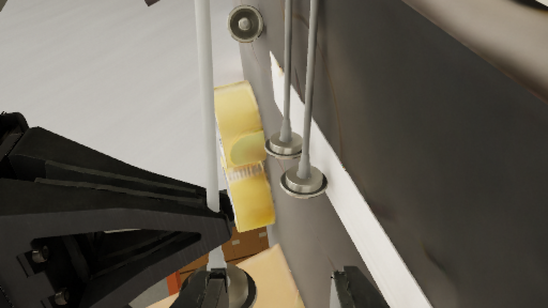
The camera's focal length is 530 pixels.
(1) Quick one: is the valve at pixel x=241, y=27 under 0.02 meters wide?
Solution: no
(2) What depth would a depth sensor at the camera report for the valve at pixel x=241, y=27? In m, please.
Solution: 0.459 meters
